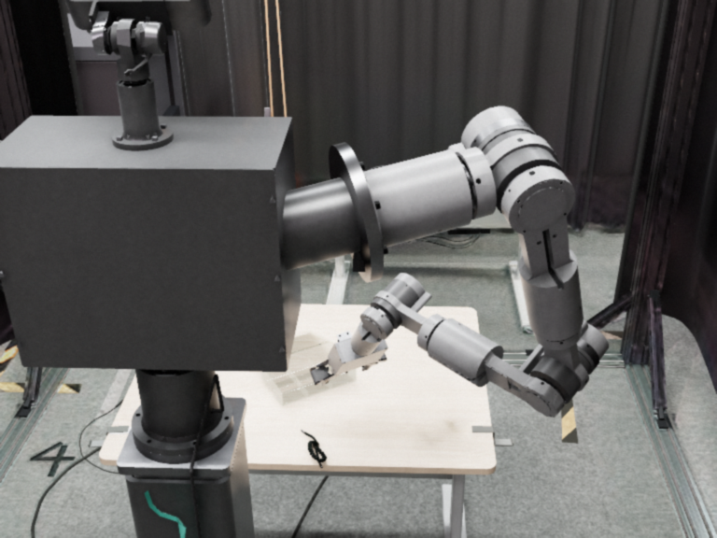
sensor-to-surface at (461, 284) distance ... 3.53m.
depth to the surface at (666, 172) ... 2.66m.
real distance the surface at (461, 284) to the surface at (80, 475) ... 1.67m.
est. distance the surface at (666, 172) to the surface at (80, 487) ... 2.00m.
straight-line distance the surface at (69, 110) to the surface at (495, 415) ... 1.75m.
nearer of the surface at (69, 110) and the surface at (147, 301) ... The surface at (147, 301).
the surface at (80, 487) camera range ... 2.54m.
